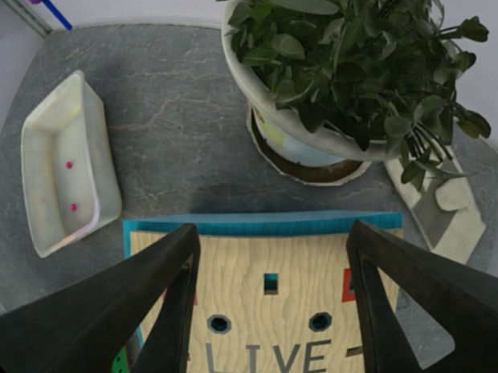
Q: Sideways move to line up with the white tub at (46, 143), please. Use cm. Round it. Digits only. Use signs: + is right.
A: -34
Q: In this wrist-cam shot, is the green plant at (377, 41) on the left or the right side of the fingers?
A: right
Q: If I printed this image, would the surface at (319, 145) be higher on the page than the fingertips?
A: Yes
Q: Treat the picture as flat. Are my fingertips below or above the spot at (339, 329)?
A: Above
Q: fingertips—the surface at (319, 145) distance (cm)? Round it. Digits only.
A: 5
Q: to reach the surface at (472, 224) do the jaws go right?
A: Yes
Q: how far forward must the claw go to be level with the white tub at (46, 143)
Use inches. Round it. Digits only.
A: 7
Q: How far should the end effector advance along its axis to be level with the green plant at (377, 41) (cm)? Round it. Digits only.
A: 9
